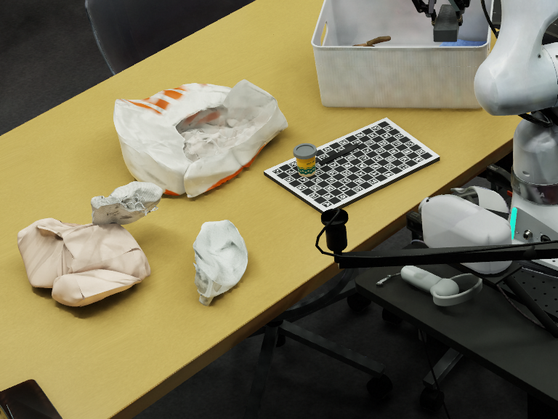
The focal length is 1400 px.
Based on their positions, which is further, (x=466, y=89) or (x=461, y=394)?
(x=461, y=394)

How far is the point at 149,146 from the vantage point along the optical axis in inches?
113.40

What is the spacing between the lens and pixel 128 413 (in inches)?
94.16

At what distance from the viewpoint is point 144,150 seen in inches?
112.68

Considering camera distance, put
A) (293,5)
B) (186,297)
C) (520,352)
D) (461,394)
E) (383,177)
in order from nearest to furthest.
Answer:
(520,352) → (186,297) → (383,177) → (293,5) → (461,394)

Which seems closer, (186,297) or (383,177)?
(186,297)

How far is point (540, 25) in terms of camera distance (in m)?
2.39

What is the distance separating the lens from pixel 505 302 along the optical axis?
2555 mm

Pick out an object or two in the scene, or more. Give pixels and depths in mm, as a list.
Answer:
- controller (439, 289): 2562 mm
- white plastic bag (221, 141): 2988 mm
- dark grey board eraser (449, 29): 3031 mm
- yellow container (306, 154): 2835 mm
- headset (482, 225): 2405 mm
- crumpled peach cloth (104, 254): 2613 mm

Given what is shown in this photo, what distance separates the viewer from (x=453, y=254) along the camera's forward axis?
7.502 feet

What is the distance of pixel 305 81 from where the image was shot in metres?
3.20

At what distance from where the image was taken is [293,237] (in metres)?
2.72

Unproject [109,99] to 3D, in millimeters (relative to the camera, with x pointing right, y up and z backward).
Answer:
(-392, 254, -3225)

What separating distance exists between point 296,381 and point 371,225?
123.0 cm

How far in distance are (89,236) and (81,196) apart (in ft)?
1.02

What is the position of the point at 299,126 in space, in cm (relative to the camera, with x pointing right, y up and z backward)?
(4.5, 18.2, -305.1)

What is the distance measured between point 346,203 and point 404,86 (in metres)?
0.38

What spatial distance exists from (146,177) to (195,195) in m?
0.11
